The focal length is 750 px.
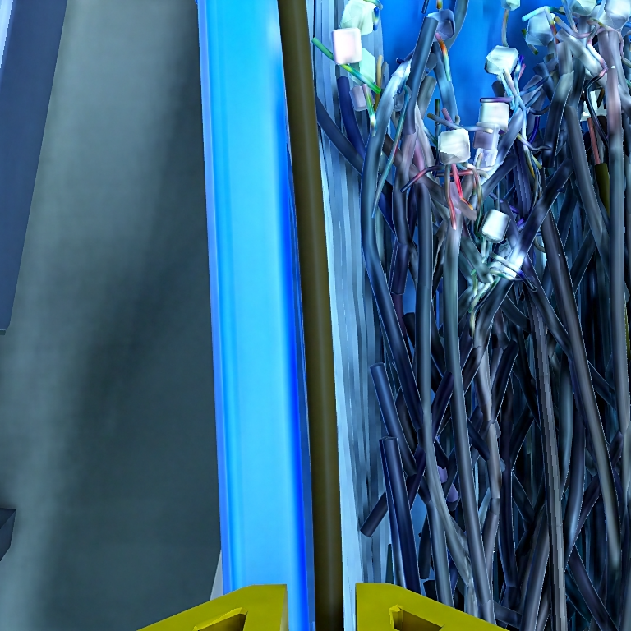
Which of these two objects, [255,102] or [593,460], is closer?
[255,102]

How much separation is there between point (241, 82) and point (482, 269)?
0.083m

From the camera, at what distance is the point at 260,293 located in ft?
0.405

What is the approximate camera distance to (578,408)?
0.187 m

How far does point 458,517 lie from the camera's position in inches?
7.98

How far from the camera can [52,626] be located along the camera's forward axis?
0.854 metres

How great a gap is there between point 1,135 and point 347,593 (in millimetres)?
239

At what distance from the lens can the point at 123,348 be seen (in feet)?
2.901

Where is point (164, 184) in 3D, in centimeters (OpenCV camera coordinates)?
(-18.1, -15.7, 90.3)

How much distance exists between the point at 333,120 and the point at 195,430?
74.7cm

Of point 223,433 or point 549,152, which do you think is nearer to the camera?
point 223,433

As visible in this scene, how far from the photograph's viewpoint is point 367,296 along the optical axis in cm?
19.6

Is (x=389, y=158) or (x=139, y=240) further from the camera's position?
(x=139, y=240)

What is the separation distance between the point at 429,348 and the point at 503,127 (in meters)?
0.059

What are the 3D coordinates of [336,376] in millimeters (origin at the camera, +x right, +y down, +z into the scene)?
(5, 15, 181)

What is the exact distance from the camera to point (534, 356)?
0.614 ft

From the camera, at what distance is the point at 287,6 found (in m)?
0.081

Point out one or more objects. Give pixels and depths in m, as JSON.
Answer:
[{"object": "dark olive-brown cable", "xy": [316, 315], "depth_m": 0.081}]
